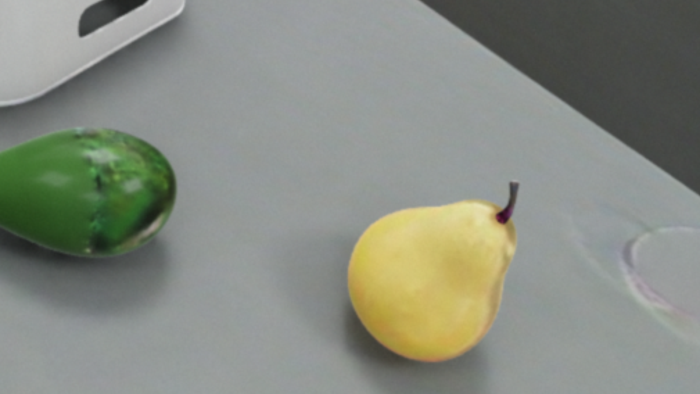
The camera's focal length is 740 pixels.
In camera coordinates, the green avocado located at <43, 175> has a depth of 31.0 centimeters.
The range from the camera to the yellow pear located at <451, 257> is 32.5 centimeters.
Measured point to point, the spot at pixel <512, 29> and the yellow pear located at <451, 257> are 110.6 centimeters apart.
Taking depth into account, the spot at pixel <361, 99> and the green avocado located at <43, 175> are 25.7 centimeters apart.
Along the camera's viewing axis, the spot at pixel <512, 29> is 134.9 centimeters out.
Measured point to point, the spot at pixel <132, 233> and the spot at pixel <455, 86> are 32.6 centimeters apart.
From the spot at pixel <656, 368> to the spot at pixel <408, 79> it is 26.7 centimeters.
